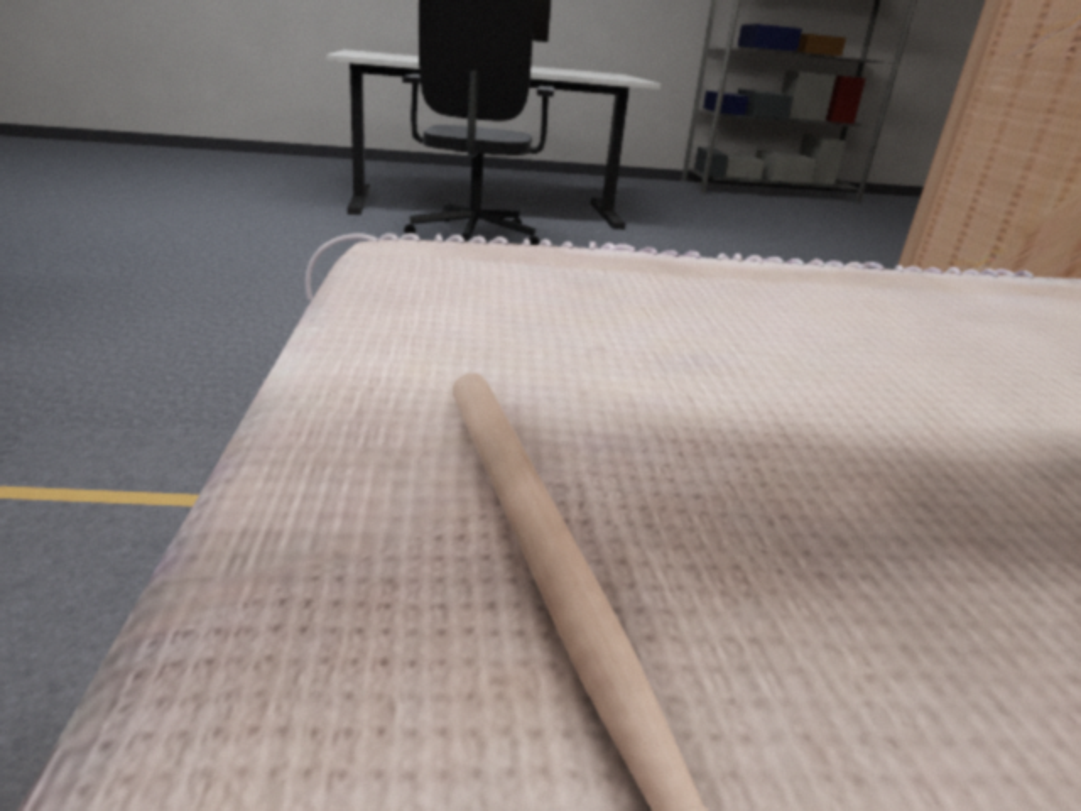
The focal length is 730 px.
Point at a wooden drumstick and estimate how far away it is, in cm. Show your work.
Pixel: (537, 533)
Endpoints: (549, 610), (599, 586)
Size in pixels = sqrt((599 - 549)^2 + (610 - 586)^2) = 55 px
Actual size: about 1.6 cm
Depth = focal length * actual size / size in pixels = 730 * 1.6 / 55 = 21.2 cm
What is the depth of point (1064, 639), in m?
0.237
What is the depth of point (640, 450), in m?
0.323
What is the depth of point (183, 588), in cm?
22.0
